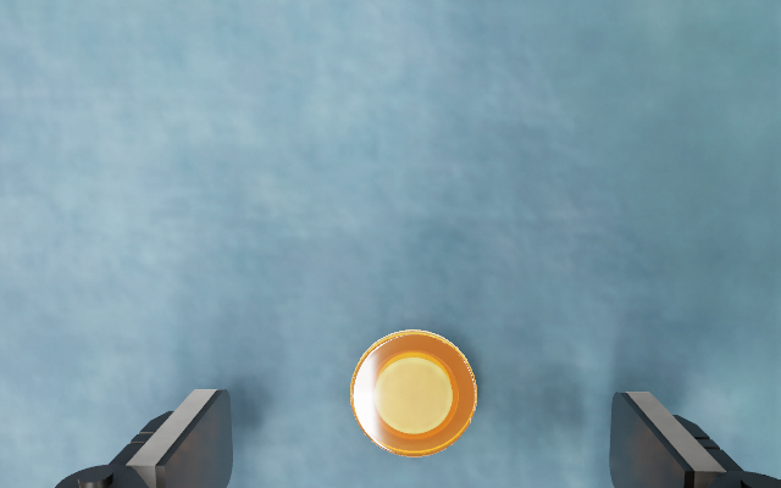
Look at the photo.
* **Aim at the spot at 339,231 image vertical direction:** Up
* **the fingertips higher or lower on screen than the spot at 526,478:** Higher
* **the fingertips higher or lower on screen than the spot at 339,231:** Lower
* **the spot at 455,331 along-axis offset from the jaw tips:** 0.6 cm
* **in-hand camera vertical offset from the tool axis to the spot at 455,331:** 2.0 cm up
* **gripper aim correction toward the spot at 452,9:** 0.7 cm to the right / 9.4 cm up
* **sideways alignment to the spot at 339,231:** 1.9 cm to the left
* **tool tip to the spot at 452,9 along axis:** 1.2 cm
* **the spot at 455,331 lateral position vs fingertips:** 0.9 cm to the right
